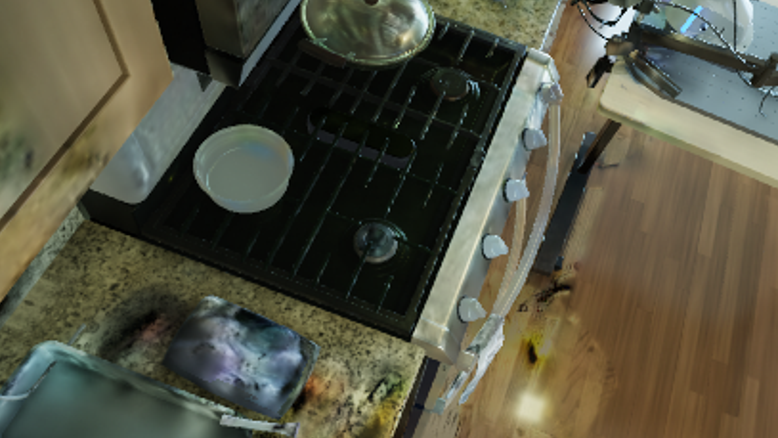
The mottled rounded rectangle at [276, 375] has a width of 0.14 m.
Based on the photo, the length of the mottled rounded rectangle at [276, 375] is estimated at 0.22 m.
